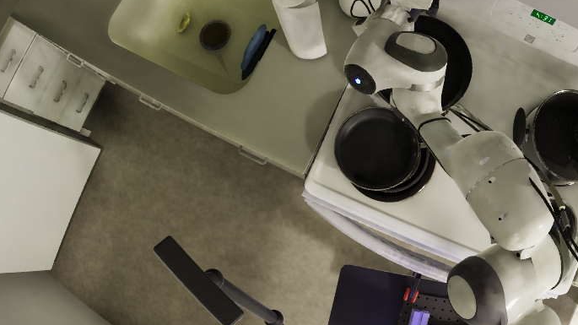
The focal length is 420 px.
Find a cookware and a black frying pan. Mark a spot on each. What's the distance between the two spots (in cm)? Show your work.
Cookware: pixel (562, 116), depth ≈ 90.7 cm
Black frying pan: pixel (380, 149), depth ≈ 103.1 cm
Difference in the image plane ≈ 43.7 cm
Depth difference = 103.1 - 90.7 = 12.4 cm
Straight-line distance = sqrt(difference in the image plane^2 + depth difference^2) = sqrt(43.7^2 + 12.4^2) = 45.4 cm
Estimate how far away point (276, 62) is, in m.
1.118
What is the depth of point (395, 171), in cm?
101.5
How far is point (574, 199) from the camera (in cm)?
98.6
